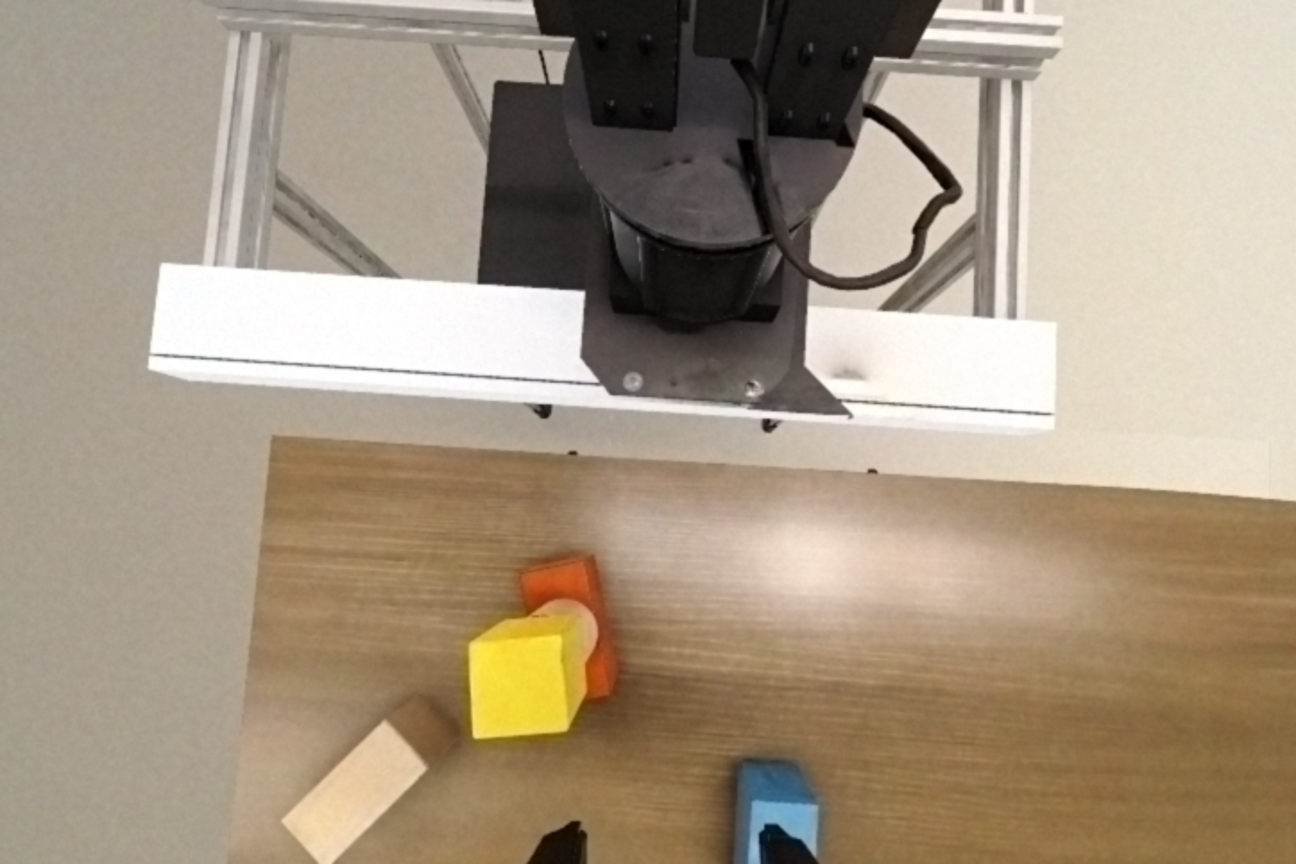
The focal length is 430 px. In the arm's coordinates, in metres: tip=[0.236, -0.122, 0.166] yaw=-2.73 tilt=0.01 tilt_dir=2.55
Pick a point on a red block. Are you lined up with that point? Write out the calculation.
Red block: pixel (598, 677)
Going straight down, the gripper lands at: (671, 721)
Gap right in the picture ≈ -0.033 m
Gap up in the picture ≈ 0.033 m
Picture right, in the arm's axes = (cos(yaw), sin(yaw)) = (cos(-2.73), sin(-2.73)) = (-0.916, -0.400)
Picture up, in the arm's axes = (-sin(yaw), cos(yaw)) = (0.400, -0.916)
Move = gap right * picture right + gap up * picture up = -0.033 * (-0.916, -0.400) + 0.033 * (0.400, -0.916) = (0.043, -0.017) m
New position = tip + move = (0.236, -0.122) + (0.043, -0.017) = (0.279, -0.139) m
Distance to move = sqrt(0.043^2 + (-0.017)^2) = 0.046 m
Lined up (within 0.02 m)? 0.046 >= 0.02, so no
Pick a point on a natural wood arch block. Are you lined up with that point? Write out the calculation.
Natural wood arch block: pixel (321, 830)
Going straight down, the gripper lands at: (671, 721)
Gap right in the picture ≈ -0.152 m
Gap up in the picture ≈ -0.033 m
Picture right, in the arm's axes = (cos(yaw), sin(yaw)) = (cos(-2.73), sin(-2.73)) = (-0.916, -0.400)
Picture up, in the arm's axes = (-sin(yaw), cos(yaw)) = (0.400, -0.916)
Move = gap right * picture right + gap up * picture up = -0.152 * (-0.916, -0.400) + (-0.033) * (0.400, -0.916) = (0.126, 0.091) m
New position = tip + move = (0.236, -0.122) + (0.126, 0.091) = (0.362, -0.031) m
Distance to move = sqrt(0.126^2 + 0.091^2) = 0.155 m
Lined up (within 0.02 m)? 0.155 >= 0.02, so no
